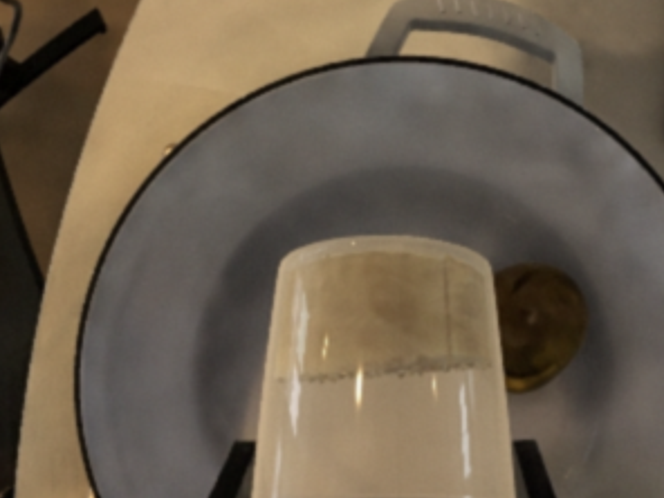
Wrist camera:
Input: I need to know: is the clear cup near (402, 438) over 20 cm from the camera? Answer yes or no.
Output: no
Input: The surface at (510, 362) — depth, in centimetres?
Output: 23.5
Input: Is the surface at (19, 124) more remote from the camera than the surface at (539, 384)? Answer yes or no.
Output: yes
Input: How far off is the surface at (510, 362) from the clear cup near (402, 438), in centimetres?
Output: 14.2
